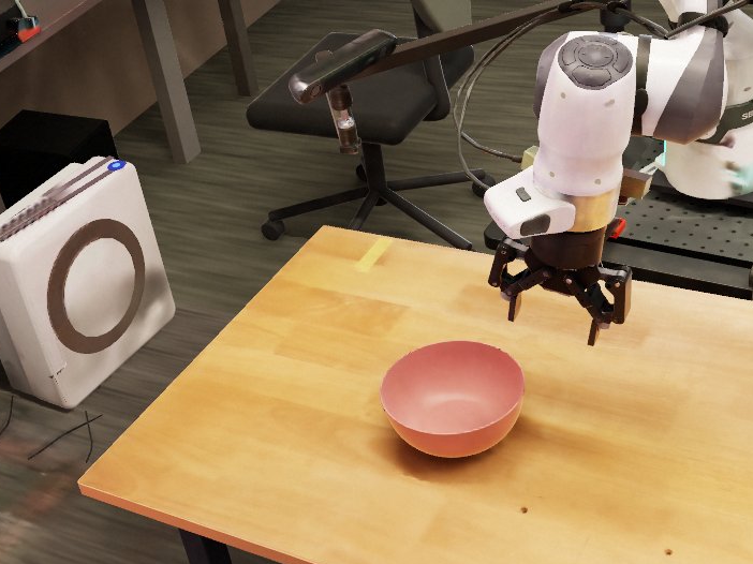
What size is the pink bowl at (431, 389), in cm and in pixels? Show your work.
Real size ≈ 16.8 cm
Opposite edges: (379, 398), (523, 398)
Apparent size = 523 - 379 = 144 px
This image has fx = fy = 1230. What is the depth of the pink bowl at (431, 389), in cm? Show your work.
Depth = focal length · real size / apparent size = 1230 · 16.8 / 144 = 143.5 cm
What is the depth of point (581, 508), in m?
1.338
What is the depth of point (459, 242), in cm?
297.9
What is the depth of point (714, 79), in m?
1.189
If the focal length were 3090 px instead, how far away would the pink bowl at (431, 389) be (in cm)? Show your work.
Depth = focal length · real size / apparent size = 3090 · 16.8 / 144 = 360.5 cm
